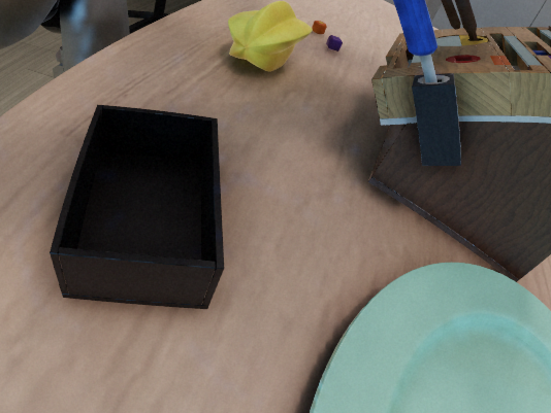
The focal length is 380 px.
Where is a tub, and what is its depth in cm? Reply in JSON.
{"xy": [160, 227], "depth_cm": 16.7}
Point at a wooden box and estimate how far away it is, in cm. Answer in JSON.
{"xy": [539, 108], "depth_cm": 14.3}
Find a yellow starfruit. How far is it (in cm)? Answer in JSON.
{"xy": [270, 44], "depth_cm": 24.7}
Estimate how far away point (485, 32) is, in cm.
22.1
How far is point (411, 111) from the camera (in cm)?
18.6
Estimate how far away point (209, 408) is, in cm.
13.1
